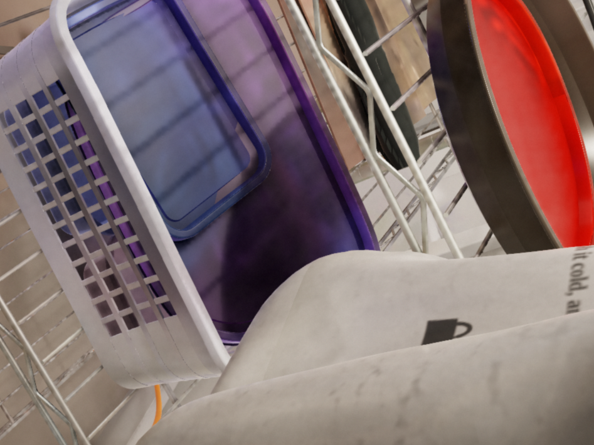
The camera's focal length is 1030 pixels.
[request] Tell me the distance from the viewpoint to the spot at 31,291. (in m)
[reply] 1.626 meters
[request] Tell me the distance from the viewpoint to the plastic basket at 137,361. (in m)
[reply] 0.698 meters
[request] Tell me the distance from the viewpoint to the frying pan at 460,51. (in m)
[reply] 0.520 meters
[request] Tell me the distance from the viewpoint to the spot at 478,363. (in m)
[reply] 0.265 meters
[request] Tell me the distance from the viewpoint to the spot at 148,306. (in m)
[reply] 0.676 meters
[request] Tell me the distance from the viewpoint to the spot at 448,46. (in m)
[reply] 0.528 meters
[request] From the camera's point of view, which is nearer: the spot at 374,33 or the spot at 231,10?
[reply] The spot at 231,10
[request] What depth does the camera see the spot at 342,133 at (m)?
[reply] 1.120 meters
